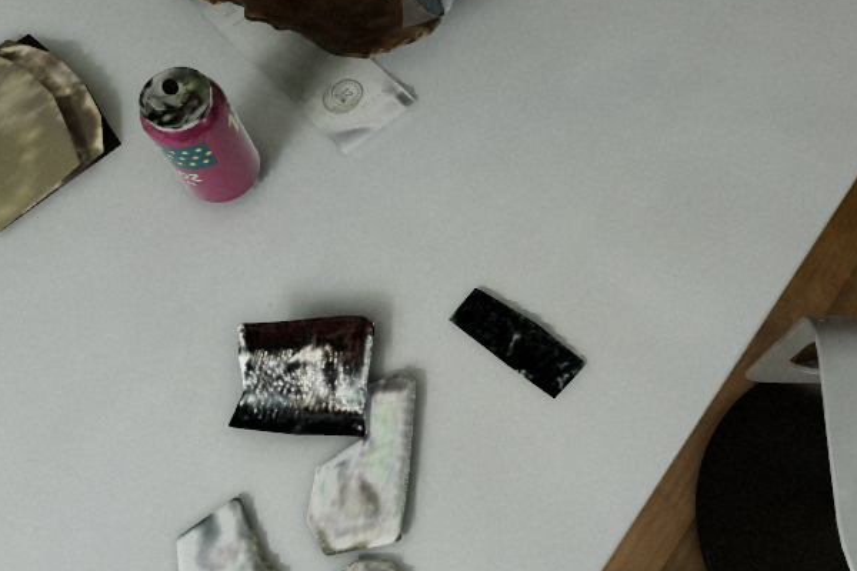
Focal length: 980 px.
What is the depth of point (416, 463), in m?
0.74
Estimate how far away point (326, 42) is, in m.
0.85
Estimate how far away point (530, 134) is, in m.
0.86
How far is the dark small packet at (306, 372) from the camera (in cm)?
73.7
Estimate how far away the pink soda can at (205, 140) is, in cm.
82.9
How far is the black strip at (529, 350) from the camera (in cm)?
79.6
